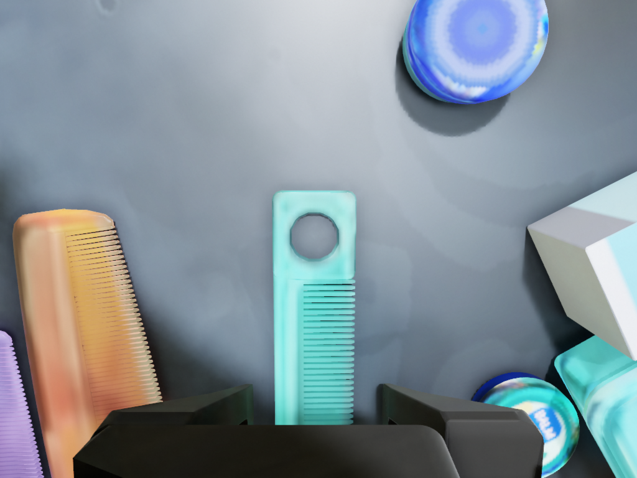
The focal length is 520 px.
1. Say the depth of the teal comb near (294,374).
Maybe 186 mm.
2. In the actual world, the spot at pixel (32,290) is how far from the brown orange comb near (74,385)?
It's about 36 mm.
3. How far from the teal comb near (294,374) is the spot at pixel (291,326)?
Close to 18 mm.
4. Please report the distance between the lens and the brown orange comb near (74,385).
184 mm.
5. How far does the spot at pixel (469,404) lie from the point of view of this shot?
121 mm or so.
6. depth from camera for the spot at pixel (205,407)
It's about 118 mm away.
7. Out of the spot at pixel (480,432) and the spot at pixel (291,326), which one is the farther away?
The spot at pixel (291,326) is farther.
